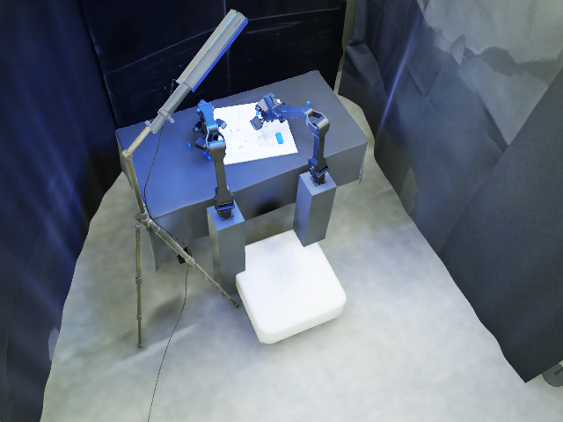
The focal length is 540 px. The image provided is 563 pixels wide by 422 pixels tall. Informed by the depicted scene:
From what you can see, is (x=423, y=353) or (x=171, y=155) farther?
(x=423, y=353)

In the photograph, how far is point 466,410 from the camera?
287.5 centimetres

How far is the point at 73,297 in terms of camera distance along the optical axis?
3.110 m

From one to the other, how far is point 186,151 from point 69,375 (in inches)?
52.57

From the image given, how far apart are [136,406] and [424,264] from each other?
1.843 metres

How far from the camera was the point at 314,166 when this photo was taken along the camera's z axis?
260.6 centimetres

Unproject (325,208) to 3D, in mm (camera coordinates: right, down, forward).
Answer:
(233, -12, 2853)

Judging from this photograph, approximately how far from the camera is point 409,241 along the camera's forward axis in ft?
11.255

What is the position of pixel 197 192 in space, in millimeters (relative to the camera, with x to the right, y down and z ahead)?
(-409, -92, 2650)

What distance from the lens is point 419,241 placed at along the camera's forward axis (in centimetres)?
343.4

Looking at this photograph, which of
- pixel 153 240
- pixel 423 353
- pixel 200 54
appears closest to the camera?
pixel 200 54

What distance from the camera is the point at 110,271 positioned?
3.212 metres

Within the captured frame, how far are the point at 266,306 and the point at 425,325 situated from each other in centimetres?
94.8

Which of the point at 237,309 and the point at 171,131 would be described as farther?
the point at 237,309

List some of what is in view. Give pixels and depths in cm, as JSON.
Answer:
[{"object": "light stand", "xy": [191, 81], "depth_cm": 209.9}]

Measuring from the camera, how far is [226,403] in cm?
283.1

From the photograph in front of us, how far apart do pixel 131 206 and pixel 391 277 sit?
1684 millimetres

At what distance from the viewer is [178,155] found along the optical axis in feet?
9.086
